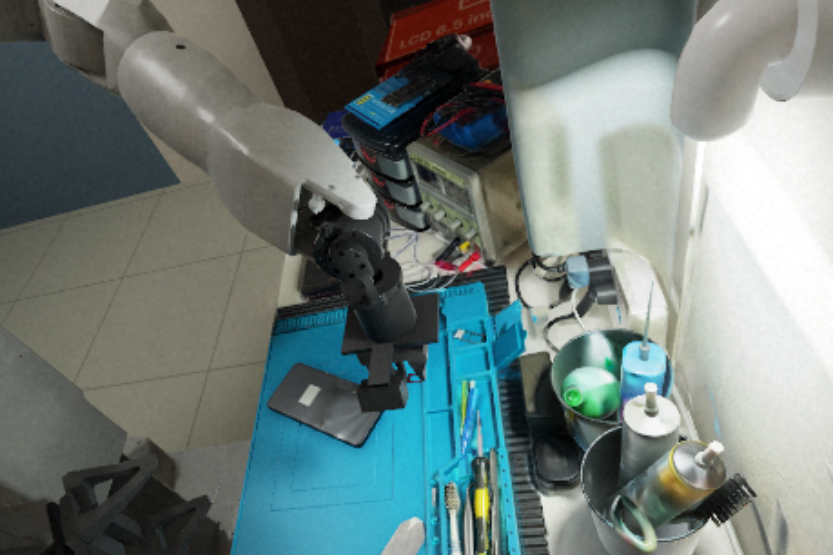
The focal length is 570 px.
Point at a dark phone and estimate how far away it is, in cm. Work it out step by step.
Position in the image: (329, 401)
Opposite edges: (315, 429), (339, 377)
Size in the image = √((339 − 315)² + (429 − 377)²) = 57 px
True size ≈ 7.5 cm
Depth = focal length × true size / size in the image = 570 × 7.5 / 57 = 75.0 cm
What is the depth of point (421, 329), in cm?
57.8
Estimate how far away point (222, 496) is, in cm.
127.5
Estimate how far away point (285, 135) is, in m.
0.525
